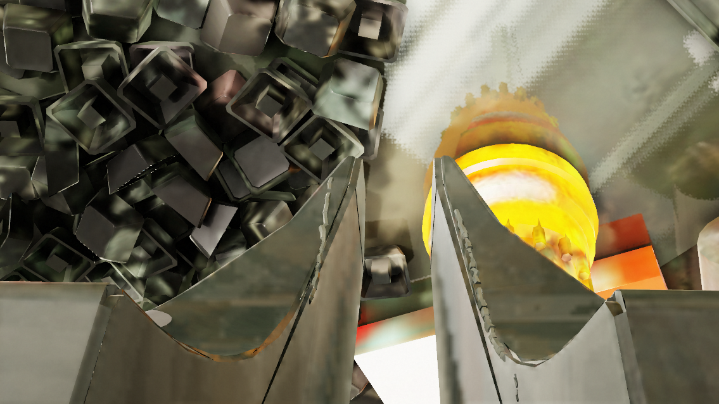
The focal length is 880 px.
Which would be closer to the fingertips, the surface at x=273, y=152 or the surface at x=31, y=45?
Should be the surface at x=273, y=152.

